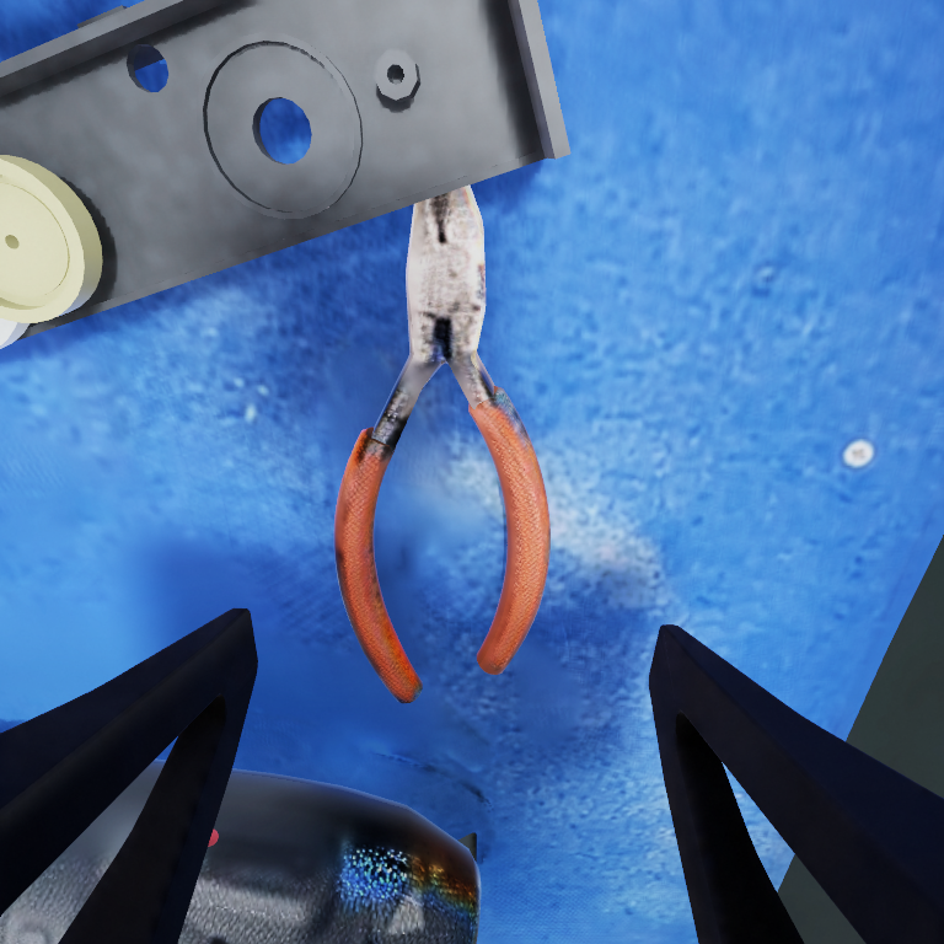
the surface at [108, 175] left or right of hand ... Left.
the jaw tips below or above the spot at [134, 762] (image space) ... Above.
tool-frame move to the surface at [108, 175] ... 53 mm to the left, 75 mm up and 19 mm forward.
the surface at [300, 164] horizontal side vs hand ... Left.
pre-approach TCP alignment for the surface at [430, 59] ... 3 mm to the left and 90 mm up.
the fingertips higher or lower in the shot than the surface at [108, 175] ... Lower.
